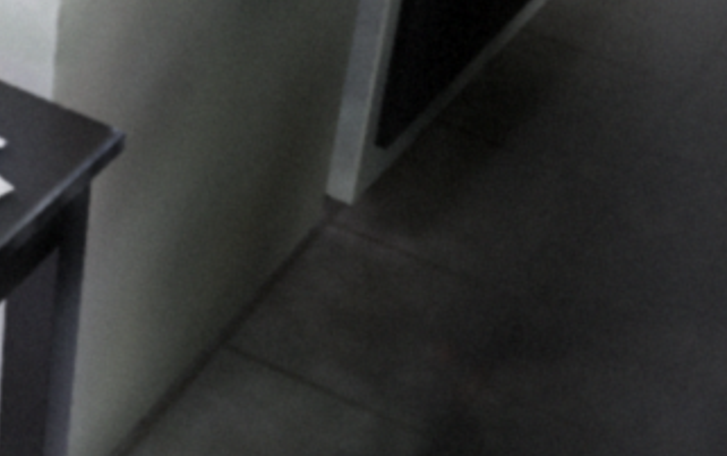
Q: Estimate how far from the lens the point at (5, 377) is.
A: 2.05 m.
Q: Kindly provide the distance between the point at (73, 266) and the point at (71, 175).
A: 0.14 m.
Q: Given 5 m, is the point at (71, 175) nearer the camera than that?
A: Yes.
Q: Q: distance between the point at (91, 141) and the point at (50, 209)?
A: 0.09 m.
